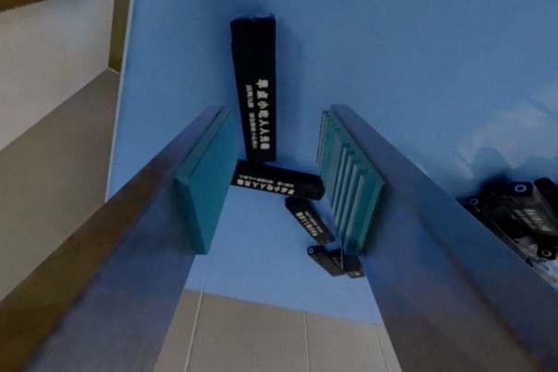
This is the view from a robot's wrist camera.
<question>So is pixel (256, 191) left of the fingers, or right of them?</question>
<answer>left</answer>
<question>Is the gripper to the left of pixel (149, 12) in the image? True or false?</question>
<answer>false</answer>
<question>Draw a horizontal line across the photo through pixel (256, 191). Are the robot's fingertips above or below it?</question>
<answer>above</answer>
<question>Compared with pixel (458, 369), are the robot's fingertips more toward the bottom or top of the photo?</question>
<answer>top</answer>
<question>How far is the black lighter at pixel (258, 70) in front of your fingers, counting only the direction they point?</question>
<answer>33 mm</answer>
